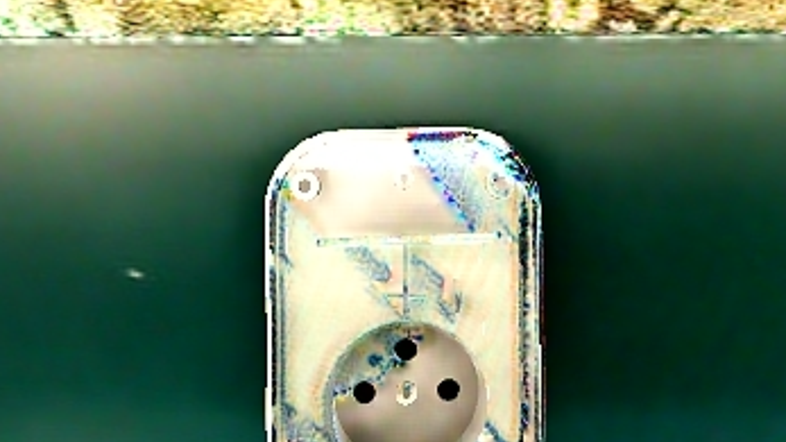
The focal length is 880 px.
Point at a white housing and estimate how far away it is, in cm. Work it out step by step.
Pixel: (413, 221)
Edge pixels: (267, 327), (543, 322)
Size in the image = sqrt((543 - 267)**2 + (327 - 322)**2) = 276 px
True size ~ 5.7 cm
Depth = focal length * true size / size in the image = 880 * 5.7 / 276 = 18.2 cm
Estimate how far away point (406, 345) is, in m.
0.205
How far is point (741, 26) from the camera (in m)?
0.172
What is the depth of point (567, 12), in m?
0.171
